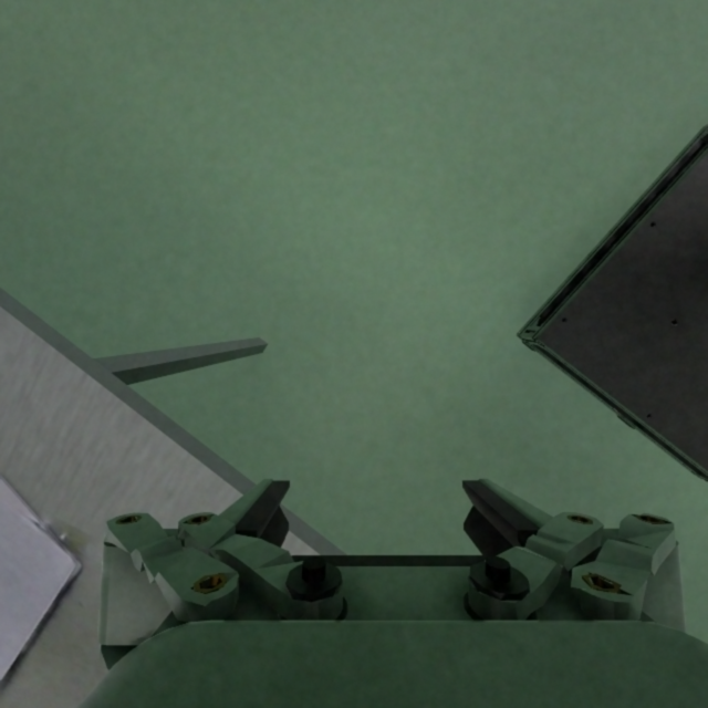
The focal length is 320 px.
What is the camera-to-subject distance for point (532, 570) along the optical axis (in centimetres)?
6.5

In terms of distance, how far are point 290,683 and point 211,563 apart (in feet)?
0.129

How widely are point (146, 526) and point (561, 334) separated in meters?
0.746

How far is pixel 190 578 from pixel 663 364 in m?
0.853

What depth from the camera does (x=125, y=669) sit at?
0.040 meters

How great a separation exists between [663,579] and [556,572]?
4.2 centimetres

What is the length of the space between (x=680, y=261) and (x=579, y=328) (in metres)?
0.208

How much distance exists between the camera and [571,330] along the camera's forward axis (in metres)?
0.651

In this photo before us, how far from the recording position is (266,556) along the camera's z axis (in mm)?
70

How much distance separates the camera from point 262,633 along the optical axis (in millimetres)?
44

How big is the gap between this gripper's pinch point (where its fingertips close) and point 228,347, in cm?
84.5

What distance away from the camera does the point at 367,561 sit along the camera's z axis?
7.7cm

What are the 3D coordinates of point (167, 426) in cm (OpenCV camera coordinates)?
(-23.7, 9.2, 41.1)

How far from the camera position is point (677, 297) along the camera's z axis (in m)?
0.616

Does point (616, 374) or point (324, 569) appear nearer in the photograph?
point (324, 569)

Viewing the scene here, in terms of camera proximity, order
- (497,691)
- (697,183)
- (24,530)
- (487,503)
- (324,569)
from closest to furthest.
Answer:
(497,691) → (324,569) → (487,503) → (24,530) → (697,183)

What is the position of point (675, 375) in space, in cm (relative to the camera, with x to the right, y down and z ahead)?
(62.6, 4.2, 63.1)

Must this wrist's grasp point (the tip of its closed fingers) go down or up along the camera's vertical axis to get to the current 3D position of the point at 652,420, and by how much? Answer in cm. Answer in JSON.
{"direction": "down", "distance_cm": 6.5}

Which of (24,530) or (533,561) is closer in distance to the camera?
(533,561)

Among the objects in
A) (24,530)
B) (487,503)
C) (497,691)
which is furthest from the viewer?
(24,530)

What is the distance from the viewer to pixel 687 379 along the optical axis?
0.628m

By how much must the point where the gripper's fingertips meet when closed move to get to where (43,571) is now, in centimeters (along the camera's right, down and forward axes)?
(-43.6, 23.0, 28.6)

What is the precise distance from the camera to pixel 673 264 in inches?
24.08

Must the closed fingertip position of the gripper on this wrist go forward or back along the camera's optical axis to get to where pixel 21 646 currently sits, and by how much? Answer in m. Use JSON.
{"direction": "forward", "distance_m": 0.308}

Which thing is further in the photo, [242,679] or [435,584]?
[435,584]

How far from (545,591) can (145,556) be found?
0.084 metres

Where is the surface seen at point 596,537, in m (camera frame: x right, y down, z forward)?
(0.062, 0.047, 0.083)
